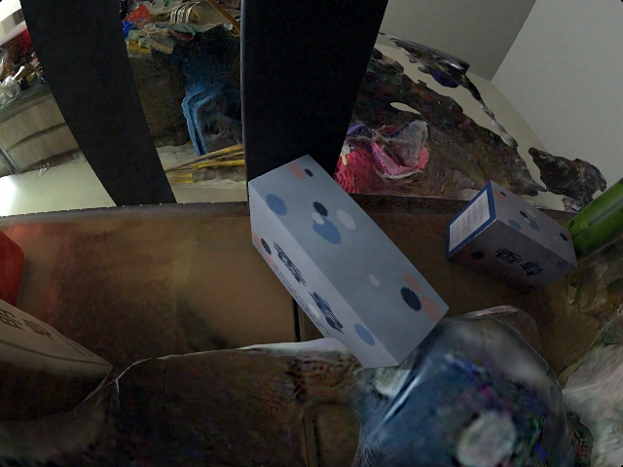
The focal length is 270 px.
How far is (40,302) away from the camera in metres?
0.116

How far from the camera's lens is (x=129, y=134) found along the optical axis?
1.680 ft

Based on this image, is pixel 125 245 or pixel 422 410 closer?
pixel 422 410

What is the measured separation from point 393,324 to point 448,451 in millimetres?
57

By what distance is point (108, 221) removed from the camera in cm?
15.7

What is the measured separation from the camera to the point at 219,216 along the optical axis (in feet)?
0.572

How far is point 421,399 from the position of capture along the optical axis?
0.266 feet

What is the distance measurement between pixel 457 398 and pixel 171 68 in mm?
1543

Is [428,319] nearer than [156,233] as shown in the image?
Yes

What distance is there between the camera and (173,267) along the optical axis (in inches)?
5.97

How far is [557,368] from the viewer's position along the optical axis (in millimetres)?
150

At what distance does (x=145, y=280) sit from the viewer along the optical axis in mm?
144

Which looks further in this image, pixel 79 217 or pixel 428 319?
pixel 79 217

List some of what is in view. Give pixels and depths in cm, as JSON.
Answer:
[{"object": "light blue soap box", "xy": [360, 299], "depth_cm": 9.8}, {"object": "stick", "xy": [174, 166], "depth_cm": 132.6}, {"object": "pale soap carton", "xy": [494, 222], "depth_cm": 13.6}]

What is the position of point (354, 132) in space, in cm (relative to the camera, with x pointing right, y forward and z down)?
(23.3, 135.5, -54.1)

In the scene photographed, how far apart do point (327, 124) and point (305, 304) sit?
0.093m

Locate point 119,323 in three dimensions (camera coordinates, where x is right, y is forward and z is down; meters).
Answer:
(-0.117, 0.127, 0.055)

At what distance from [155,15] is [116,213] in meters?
1.854
